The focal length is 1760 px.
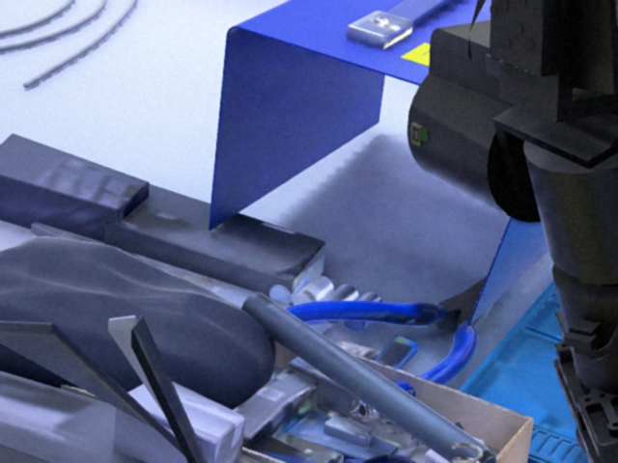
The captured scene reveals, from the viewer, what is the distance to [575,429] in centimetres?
84.9

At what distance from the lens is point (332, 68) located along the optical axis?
1.083 metres

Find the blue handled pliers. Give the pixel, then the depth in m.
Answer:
(355,311), 0.929 m

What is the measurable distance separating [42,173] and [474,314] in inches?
10.75

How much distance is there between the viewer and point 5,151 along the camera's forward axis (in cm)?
105.0

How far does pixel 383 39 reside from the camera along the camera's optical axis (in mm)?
937

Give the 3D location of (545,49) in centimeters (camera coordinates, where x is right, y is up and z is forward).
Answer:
(8.2, 6.3, 61.0)

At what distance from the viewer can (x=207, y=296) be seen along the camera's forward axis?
0.885 metres

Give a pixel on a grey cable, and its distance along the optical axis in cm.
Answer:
(86, 49), 125.9 cm

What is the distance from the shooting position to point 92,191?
3.326 ft

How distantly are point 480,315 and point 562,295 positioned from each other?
0.275 m

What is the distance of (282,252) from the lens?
985 millimetres

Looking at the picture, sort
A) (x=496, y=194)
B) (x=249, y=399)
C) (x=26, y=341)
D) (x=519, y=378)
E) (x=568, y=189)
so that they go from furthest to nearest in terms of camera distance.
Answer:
1. (x=519, y=378)
2. (x=249, y=399)
3. (x=26, y=341)
4. (x=496, y=194)
5. (x=568, y=189)

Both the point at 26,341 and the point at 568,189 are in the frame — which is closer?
the point at 568,189

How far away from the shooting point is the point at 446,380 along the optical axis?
89.4 centimetres

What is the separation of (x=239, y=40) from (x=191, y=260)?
0.127 m

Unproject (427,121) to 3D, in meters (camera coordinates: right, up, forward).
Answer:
(0.048, 0.045, 0.720)

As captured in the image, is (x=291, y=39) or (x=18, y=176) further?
(x=18, y=176)

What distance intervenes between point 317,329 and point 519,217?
0.261m
